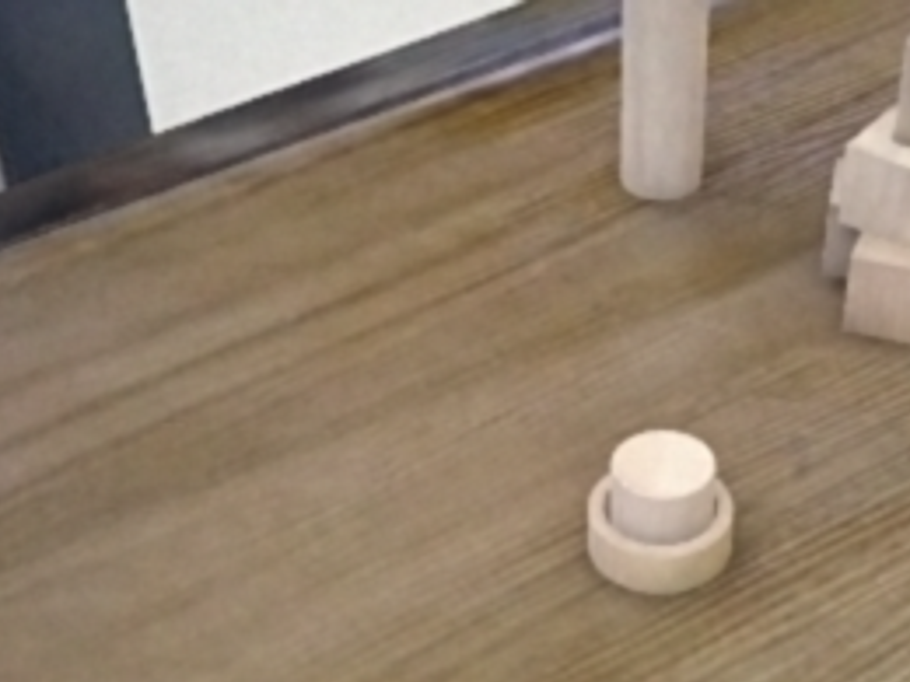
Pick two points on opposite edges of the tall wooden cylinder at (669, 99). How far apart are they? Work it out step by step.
Real size: about 2.8 cm
Edges: (623, 98), (703, 100)
Size in the image = sqrt((703 - 623)^2 + (100 - 98)^2) = 80 px
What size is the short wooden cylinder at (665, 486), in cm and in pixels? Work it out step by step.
Real size: about 3.3 cm
Edges: (665, 431), (665, 544)
Size in the image = 544 - 431 = 113 px
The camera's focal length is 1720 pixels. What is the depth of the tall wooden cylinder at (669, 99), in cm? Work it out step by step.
Depth = focal length * real size / size in the image = 1720 * 2.8 / 80 = 60.2 cm
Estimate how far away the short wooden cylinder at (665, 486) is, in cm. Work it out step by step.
Depth = focal length * real size / size in the image = 1720 * 3.3 / 113 = 50.2 cm
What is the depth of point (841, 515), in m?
0.501
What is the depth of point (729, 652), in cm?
46.2
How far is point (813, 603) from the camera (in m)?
0.475
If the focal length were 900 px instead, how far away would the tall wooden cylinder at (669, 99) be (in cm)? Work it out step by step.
Depth = focal length * real size / size in the image = 900 * 2.8 / 80 = 31.5 cm
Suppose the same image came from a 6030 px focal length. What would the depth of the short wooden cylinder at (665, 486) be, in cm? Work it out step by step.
Depth = focal length * real size / size in the image = 6030 * 3.3 / 113 = 176.1 cm
